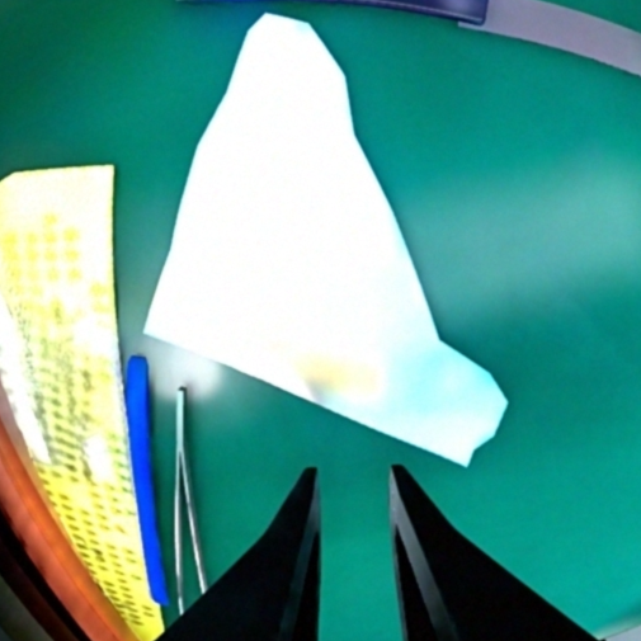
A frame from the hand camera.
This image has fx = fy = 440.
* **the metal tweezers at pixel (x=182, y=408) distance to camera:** 5.5 in
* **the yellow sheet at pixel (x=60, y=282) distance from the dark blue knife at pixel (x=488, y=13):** 6.4 in
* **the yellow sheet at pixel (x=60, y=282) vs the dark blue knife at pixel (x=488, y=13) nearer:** The dark blue knife
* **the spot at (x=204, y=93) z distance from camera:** 4.6 in
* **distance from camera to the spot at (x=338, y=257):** 4.9 in
